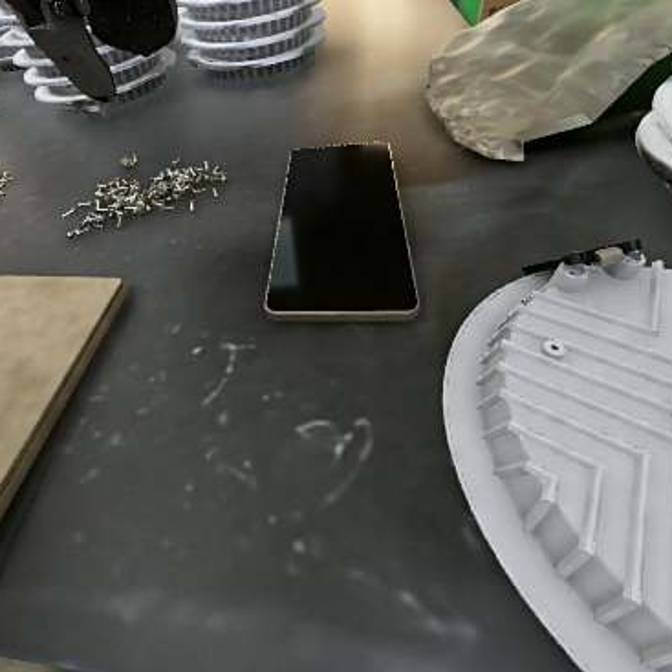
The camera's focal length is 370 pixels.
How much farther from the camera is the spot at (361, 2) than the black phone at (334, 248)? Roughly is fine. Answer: Around 34 cm deeper.
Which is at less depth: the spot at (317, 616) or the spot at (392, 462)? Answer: Pretty sure it's the spot at (317, 616).
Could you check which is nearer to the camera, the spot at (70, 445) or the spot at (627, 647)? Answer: It's the spot at (627, 647).
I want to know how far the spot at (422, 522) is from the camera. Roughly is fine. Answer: It's roughly 15 cm from the lens.
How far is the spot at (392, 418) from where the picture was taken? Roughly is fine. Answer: Close to 17 cm.
